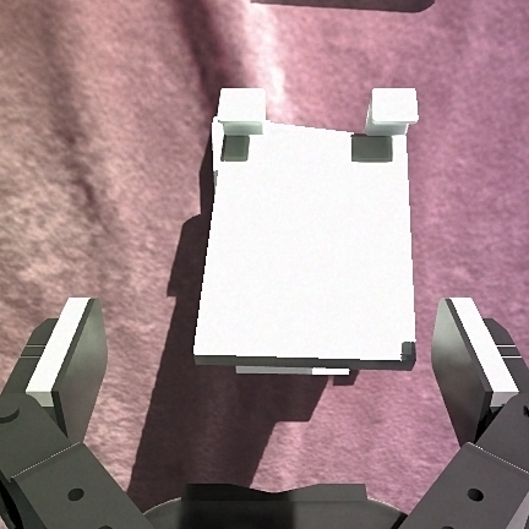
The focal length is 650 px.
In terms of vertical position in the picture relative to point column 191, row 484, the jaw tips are further up.
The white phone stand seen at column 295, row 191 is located 5.1 cm from the end effector's fingertips.
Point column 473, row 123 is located 11.7 cm from the end effector's fingertips.
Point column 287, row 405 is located 14.7 cm from the end effector's fingertips.
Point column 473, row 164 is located 11.7 cm from the end effector's fingertips.
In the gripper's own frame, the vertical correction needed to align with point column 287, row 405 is 11.6 cm down.
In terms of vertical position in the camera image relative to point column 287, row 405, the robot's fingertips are further up.
